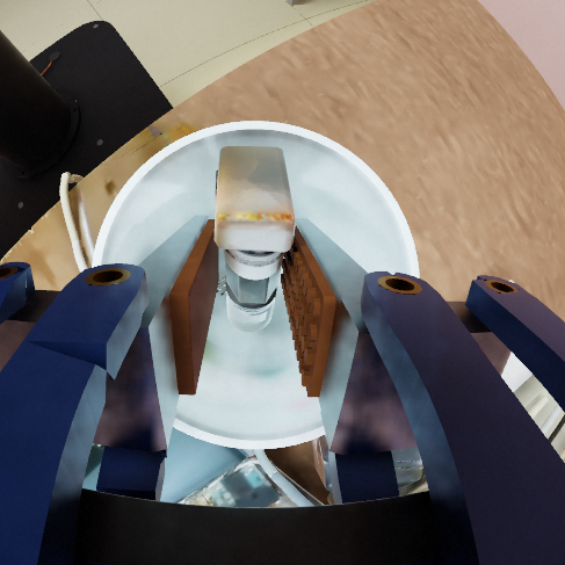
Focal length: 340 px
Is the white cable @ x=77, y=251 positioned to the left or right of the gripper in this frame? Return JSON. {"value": "left"}
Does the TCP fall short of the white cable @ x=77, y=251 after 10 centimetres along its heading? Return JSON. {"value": false}
